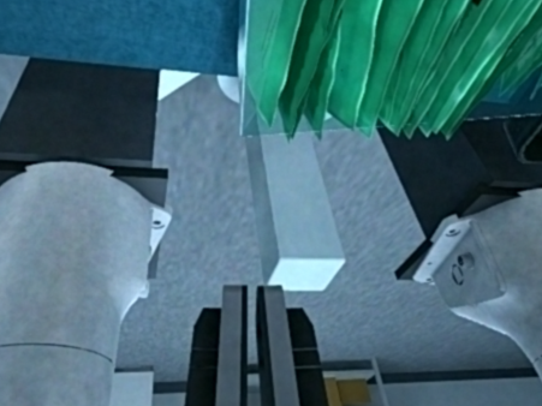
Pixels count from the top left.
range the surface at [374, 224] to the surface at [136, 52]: 1844 millimeters
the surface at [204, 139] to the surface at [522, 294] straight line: 1084 millimeters
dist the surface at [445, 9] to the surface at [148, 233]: 306 millimeters
